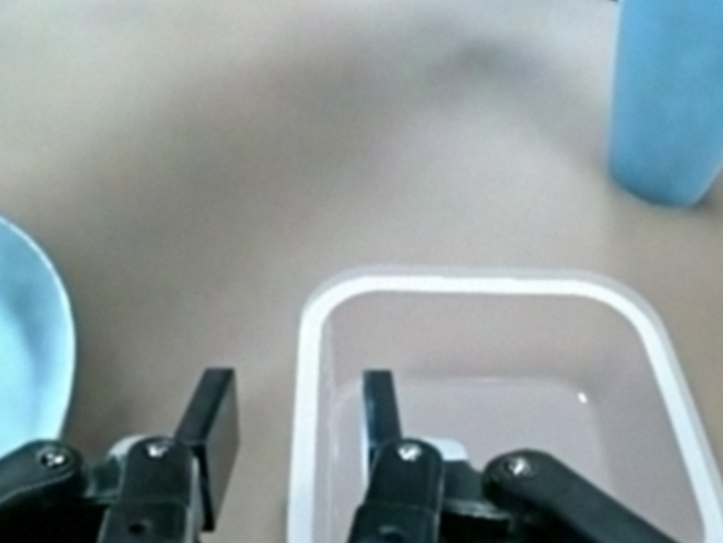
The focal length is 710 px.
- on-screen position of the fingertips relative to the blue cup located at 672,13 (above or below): Below
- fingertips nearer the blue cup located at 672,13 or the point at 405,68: The blue cup located at 672,13
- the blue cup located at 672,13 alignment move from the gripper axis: Right: 134mm, then up: 104mm
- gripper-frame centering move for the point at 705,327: Right: 146mm, then down: 12mm
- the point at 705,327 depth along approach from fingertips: 77mm
